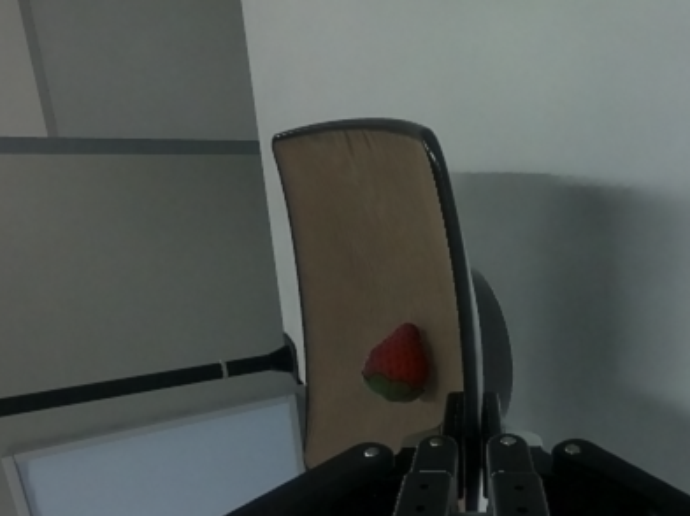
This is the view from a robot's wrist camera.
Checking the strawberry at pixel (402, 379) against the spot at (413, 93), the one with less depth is the strawberry at pixel (402, 379).
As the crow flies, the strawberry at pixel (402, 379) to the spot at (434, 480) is 0.129 meters.
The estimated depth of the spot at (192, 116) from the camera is 1.425 meters.
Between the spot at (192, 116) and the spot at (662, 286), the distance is 1.306 meters.
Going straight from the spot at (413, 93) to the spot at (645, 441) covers 0.303 meters.
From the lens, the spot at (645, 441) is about 0.249 meters away.
